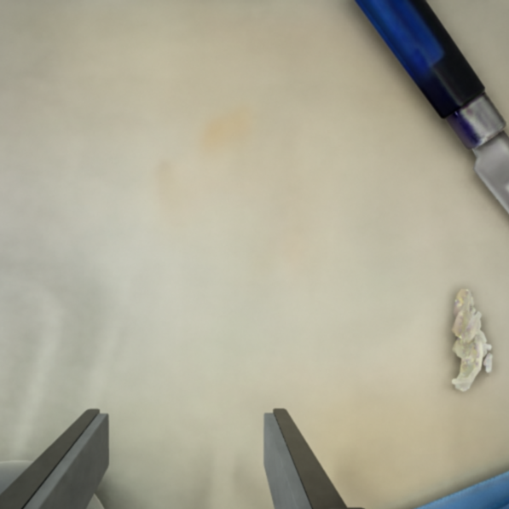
<question>Should the hand be moved left or right to match up with the silver knife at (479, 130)?</question>
<answer>Right.</answer>
<question>Left or right: which way must the jaws travel to line up with the food scraps?</question>
<answer>Right.</answer>
<question>Tell me how far the end effector's fingertips are from the surface at (37, 408).</question>
<answer>About 135 mm.</answer>
<question>Lateral shift needed to align the end effector with the surface at (245, 401)?</question>
<answer>Right: 28 mm.</answer>
